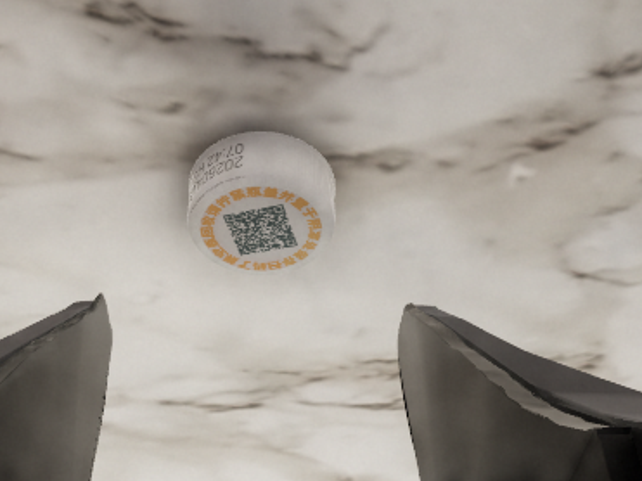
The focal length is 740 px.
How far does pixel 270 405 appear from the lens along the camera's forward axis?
220mm

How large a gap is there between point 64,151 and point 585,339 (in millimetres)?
140

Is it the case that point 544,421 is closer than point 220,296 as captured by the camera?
Yes

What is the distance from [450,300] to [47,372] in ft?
0.374

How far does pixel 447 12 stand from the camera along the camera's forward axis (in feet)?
0.419

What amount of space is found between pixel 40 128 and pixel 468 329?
0.090m

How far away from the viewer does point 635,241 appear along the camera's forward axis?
17.3 cm

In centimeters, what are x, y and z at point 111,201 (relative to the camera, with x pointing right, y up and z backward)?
(-4.5, 0.8, -15.7)

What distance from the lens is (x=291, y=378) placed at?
21.0 centimetres

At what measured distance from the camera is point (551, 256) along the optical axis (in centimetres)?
17.5

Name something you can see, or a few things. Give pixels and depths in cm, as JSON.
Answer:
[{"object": "white bottle cap", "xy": [253, 205], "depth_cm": 14.1}]

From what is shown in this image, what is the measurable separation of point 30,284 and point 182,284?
0.122 feet

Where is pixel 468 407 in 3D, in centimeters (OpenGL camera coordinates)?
(1.8, -2.1, -9.5)

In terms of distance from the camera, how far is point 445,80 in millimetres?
138

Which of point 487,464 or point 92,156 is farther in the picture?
point 92,156

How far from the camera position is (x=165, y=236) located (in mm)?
165

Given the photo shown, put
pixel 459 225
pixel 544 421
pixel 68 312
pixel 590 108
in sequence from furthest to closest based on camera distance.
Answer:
pixel 459 225 → pixel 590 108 → pixel 68 312 → pixel 544 421

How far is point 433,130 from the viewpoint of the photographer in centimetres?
14.7
